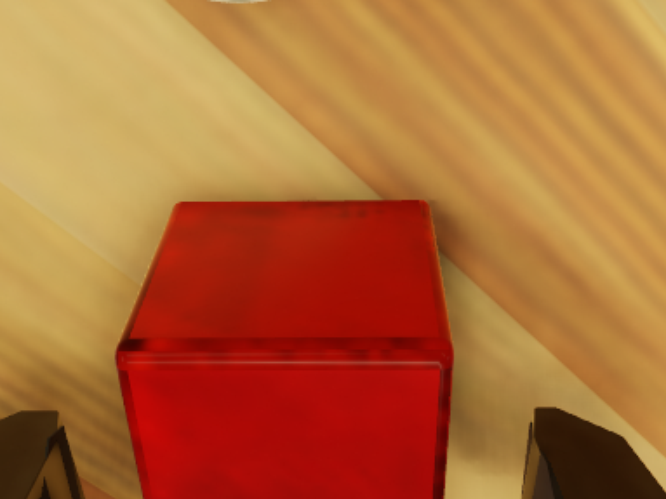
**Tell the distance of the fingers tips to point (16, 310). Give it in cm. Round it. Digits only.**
4

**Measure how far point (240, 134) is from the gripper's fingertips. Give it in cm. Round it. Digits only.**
4

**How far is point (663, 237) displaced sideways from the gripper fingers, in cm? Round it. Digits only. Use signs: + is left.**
-4

